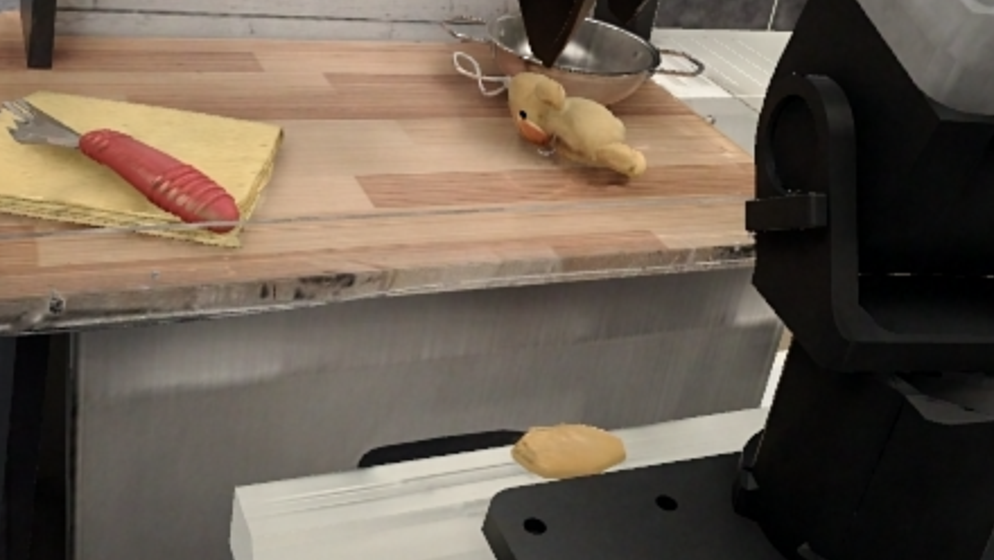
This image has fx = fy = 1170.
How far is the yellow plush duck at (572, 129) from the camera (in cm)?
58.8
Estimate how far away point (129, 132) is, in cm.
51.1
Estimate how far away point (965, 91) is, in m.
0.247
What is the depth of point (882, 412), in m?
0.276
